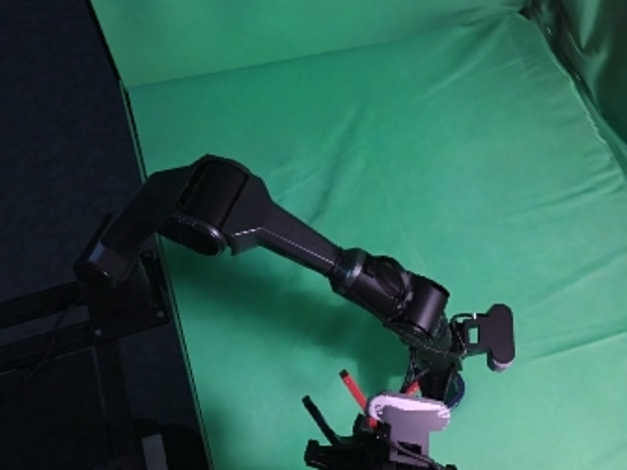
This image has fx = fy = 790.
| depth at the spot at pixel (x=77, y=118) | 230.1 centimetres |
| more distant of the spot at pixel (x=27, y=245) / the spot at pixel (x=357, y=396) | the spot at pixel (x=27, y=245) |
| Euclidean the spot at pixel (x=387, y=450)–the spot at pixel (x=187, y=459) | 94.6 centimetres |
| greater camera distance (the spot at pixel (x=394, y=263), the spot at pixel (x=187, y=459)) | the spot at pixel (x=187, y=459) |
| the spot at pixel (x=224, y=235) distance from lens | 83.5 centimetres |
